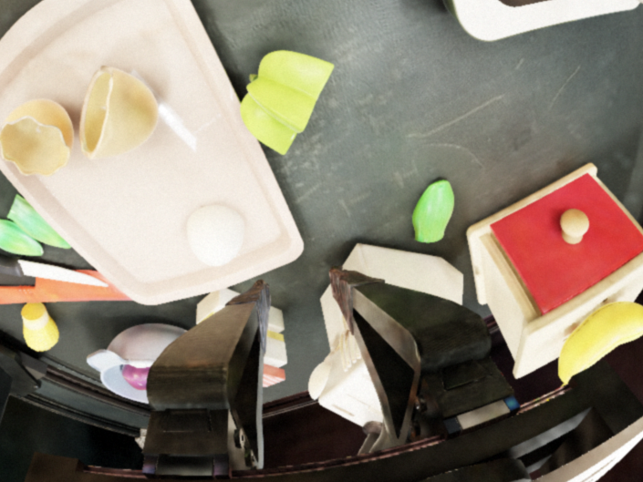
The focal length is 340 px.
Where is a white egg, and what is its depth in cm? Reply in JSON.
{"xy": [211, 226], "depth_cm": 20.0}
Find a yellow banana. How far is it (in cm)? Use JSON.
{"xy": [587, 347], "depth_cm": 18.3}
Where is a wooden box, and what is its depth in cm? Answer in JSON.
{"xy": [546, 251], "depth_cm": 21.6}
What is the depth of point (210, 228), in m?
0.20
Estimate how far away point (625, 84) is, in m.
0.17
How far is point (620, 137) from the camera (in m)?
0.21
